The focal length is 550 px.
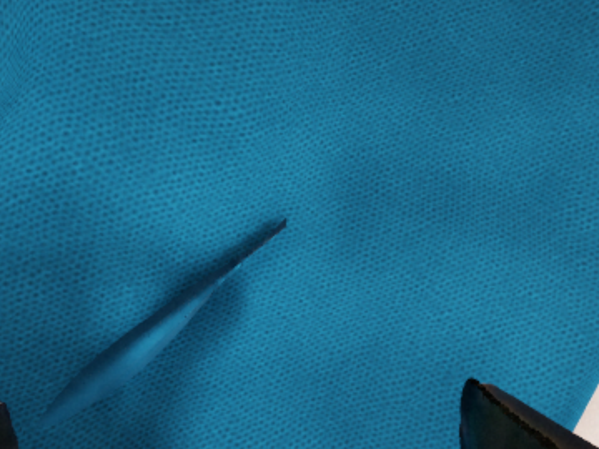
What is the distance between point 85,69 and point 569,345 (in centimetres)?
13.8

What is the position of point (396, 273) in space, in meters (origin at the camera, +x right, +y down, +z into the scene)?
(0.024, 0.013, 0.146)

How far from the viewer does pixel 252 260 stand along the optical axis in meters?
0.143

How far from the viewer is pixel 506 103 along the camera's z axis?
0.530 feet

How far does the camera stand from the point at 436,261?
147 mm

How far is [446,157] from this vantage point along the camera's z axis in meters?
0.158

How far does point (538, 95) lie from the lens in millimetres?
163

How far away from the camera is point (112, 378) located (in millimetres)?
130

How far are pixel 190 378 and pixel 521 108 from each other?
4.53 inches

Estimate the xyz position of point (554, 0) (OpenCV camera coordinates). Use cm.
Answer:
(6.5, -5.8, 16.2)

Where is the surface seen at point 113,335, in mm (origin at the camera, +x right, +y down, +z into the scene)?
(-49, 29, 135)

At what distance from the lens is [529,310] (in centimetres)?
15.1

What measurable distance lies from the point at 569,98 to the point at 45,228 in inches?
5.59

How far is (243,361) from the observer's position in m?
0.147

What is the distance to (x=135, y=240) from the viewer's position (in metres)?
0.133
